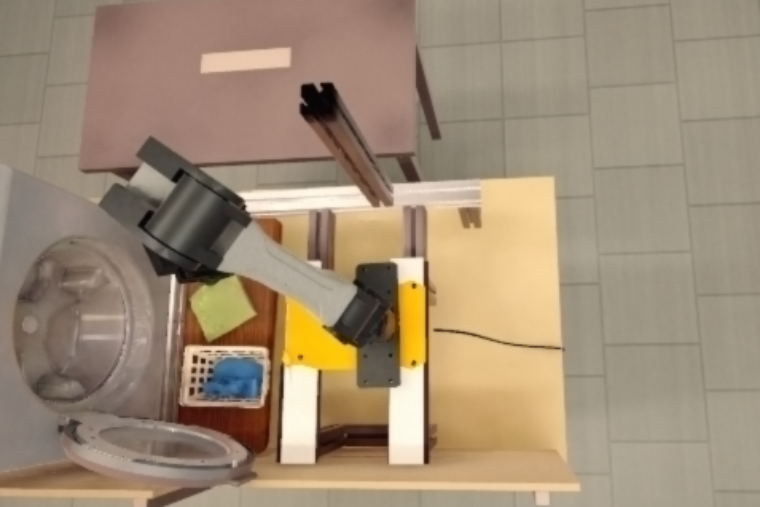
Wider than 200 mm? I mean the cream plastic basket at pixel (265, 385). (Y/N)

N

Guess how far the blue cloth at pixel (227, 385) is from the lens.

936 mm

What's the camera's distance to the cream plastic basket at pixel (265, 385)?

922 mm

